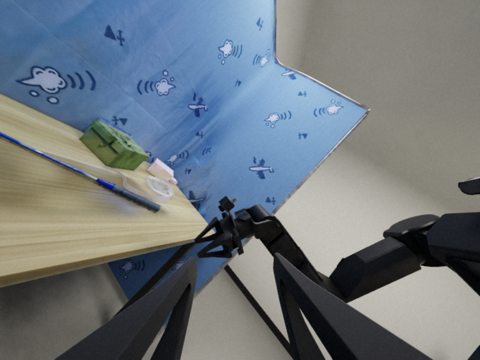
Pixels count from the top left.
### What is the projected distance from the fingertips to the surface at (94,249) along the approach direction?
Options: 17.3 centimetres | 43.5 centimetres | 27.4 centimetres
17.3 centimetres

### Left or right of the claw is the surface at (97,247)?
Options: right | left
left

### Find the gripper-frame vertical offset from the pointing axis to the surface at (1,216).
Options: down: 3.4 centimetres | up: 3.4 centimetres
down: 3.4 centimetres

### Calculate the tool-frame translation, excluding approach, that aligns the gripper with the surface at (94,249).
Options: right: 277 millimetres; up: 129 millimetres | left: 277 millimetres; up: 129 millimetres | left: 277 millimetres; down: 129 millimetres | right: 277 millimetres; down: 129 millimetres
left: 277 millimetres; down: 129 millimetres

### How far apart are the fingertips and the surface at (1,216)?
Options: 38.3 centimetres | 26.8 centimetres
38.3 centimetres

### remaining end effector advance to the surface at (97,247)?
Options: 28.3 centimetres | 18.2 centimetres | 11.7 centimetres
18.2 centimetres

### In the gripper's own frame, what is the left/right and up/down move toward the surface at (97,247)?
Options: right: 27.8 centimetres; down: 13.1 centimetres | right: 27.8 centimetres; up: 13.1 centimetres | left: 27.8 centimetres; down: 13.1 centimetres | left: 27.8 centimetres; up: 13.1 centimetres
left: 27.8 centimetres; down: 13.1 centimetres

